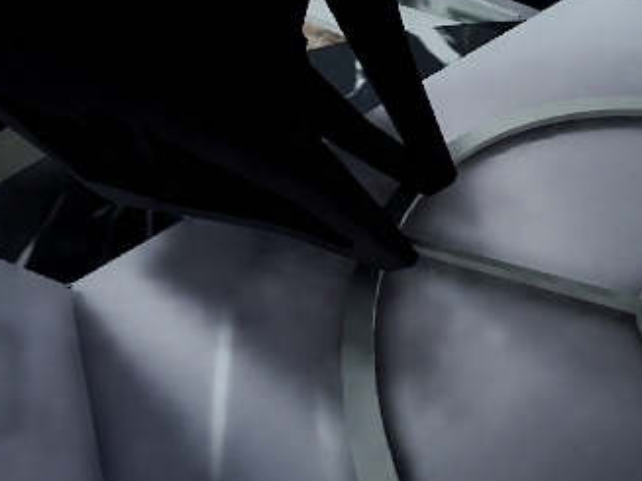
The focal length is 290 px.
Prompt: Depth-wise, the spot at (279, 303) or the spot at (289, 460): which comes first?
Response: The spot at (289, 460)

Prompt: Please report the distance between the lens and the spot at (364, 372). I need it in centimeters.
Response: 7.1 cm

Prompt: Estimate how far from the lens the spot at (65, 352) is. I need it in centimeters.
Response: 9.8 cm

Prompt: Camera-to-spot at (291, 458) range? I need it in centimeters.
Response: 7.1 cm

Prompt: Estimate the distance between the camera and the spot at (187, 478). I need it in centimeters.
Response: 7.2 cm

